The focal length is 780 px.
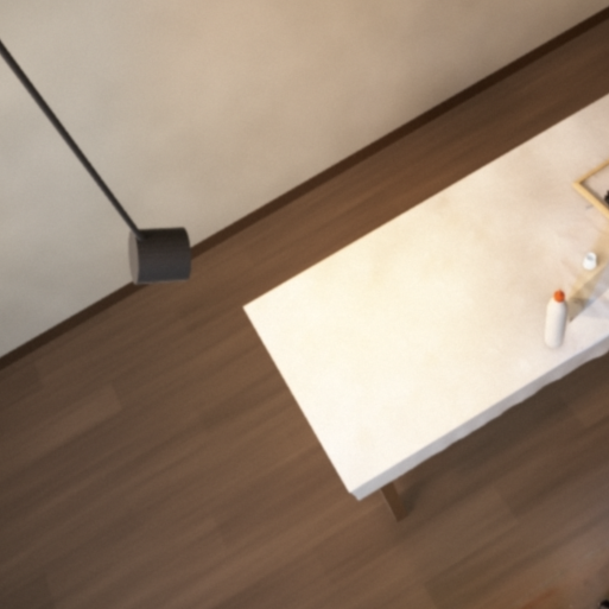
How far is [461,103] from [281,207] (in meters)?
1.101

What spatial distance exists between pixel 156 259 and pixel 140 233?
71mm

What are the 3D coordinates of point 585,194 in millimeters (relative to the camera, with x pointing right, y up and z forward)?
(954, 375, 2626)

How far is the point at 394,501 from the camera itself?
2.908 metres

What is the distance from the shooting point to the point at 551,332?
233.2cm

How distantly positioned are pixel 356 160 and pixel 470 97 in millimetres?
702

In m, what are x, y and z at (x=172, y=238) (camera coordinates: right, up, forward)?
(-0.312, 0.157, 1.832)

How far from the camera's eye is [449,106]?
13.312 ft

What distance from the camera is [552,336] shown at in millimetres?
2347

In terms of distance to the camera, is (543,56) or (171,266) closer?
(171,266)

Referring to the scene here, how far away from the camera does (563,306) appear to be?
2.201 metres

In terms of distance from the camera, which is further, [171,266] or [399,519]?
[399,519]

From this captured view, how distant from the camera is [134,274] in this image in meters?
1.852

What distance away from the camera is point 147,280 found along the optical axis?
6.026 feet

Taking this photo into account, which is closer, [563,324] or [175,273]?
[175,273]

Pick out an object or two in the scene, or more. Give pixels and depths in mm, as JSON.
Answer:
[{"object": "bottle", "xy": [557, 305], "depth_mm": 2199}]

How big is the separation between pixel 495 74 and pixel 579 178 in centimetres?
158.4

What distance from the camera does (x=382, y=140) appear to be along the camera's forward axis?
4011 mm
